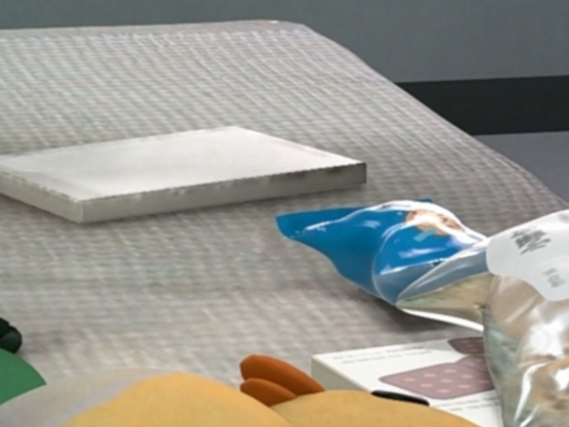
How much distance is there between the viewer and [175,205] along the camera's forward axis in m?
1.37

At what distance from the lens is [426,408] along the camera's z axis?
800 millimetres

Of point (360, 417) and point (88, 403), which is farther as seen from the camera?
point (360, 417)

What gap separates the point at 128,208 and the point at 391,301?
19.0 centimetres

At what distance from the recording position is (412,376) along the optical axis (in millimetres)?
1021

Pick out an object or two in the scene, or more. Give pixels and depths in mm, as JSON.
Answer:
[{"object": "white flat box", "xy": [59, 191], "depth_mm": 1366}]

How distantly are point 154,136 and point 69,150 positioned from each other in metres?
0.05

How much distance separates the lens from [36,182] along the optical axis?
4.539ft

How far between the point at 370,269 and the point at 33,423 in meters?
0.49

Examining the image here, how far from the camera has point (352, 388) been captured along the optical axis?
1.02 meters

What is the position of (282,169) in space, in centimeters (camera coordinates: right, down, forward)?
(-0.1, -1.9, 141.0)

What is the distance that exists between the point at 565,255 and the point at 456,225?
0.680 ft

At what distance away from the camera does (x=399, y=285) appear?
46.83 inches

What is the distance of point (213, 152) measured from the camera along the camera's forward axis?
4.744ft

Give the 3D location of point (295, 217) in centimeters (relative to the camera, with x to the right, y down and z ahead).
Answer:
(0.4, 0.2, 124.3)

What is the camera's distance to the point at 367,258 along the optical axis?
1.22 metres
